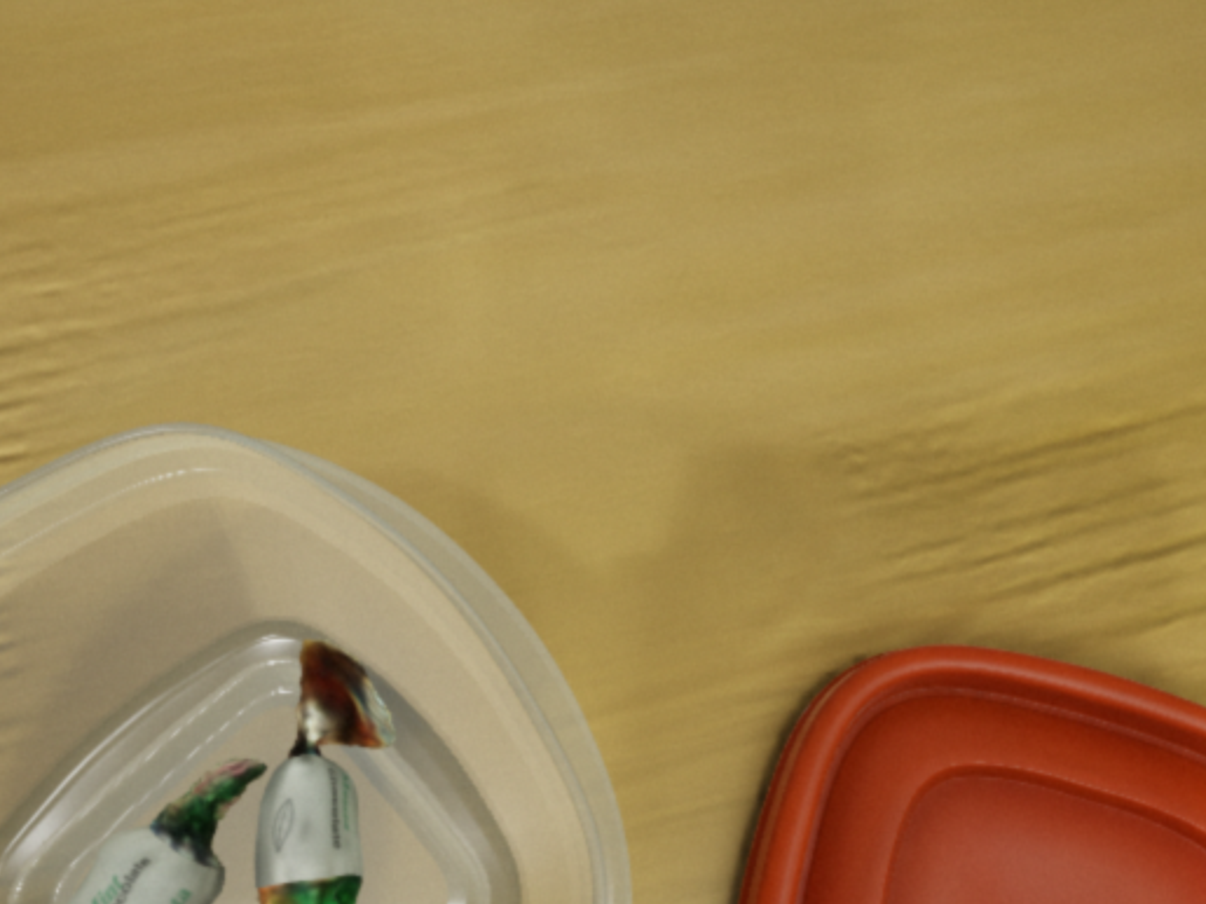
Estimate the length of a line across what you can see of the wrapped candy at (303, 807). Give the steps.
True size: about 1.8 cm
Opposite edges: (260, 800), (358, 818)
Apparent size = sqrt((358 - 260)^2 + (818 - 800)^2) = 100 px
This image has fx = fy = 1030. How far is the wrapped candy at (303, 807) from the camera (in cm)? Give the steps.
Depth = focal length * true size / apparent size = 1030 * 1.8 / 100 = 18.5 cm
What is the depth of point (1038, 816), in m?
0.19
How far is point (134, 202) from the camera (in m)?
0.26
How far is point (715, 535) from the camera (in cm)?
22.3
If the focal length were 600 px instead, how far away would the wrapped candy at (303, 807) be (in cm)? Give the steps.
Depth = focal length * true size / apparent size = 600 * 1.8 / 100 = 10.8 cm
